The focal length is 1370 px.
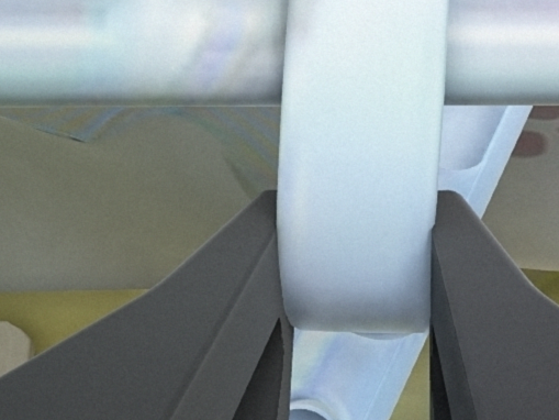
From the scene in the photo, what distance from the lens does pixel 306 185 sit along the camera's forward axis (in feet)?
0.415

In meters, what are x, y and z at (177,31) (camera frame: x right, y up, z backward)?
(-0.010, 0.017, -0.131)

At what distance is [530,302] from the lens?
4.19 inches

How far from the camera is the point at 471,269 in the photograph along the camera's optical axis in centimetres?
11.5

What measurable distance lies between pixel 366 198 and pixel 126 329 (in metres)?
0.032

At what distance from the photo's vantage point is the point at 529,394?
0.089 metres

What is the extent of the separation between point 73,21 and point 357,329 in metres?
0.043

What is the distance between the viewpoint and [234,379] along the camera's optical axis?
0.111 m

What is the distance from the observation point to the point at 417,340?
0.213 metres

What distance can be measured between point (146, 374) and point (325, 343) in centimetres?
11.3

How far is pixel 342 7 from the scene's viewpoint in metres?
0.124

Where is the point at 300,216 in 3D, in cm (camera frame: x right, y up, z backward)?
(0.2, -0.1, -12.8)

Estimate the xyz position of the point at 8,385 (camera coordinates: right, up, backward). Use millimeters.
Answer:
(-18, -12, -94)

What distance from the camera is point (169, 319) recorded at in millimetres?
105

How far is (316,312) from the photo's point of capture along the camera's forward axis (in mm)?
139

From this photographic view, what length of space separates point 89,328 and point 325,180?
0.031 metres

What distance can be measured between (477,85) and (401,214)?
15 millimetres
